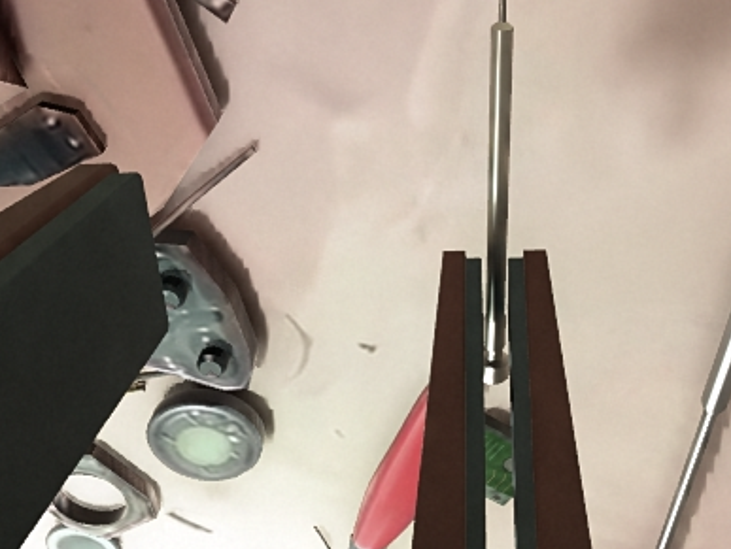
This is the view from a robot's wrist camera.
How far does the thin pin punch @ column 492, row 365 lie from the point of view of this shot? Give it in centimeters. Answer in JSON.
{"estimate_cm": 18.7}
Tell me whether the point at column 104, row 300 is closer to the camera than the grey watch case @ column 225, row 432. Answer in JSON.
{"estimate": true}
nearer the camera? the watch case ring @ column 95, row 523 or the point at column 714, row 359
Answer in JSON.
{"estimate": "point at column 714, row 359"}
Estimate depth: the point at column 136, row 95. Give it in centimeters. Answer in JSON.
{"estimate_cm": 20.3}
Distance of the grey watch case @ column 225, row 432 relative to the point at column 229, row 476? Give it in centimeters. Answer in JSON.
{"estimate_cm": 1.8}
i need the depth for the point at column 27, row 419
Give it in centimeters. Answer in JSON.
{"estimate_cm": 7.4}
